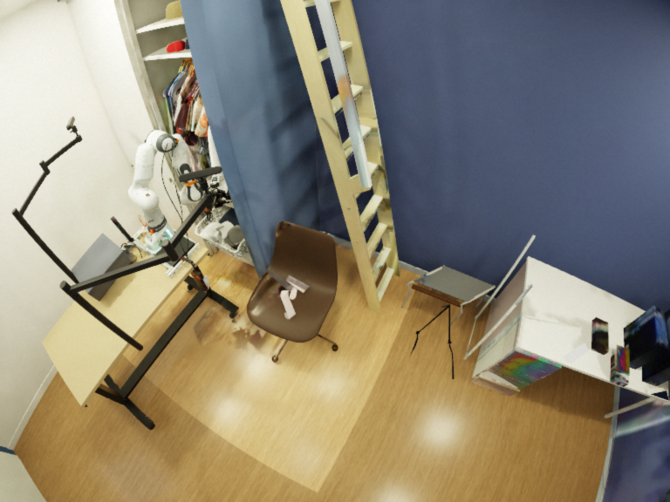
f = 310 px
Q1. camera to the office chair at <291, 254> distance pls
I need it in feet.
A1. 6.6 feet

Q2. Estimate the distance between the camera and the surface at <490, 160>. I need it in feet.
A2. 5.1 feet

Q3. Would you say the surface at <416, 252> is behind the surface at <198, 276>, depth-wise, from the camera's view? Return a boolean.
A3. true

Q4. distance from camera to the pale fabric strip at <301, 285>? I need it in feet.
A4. 6.6 feet

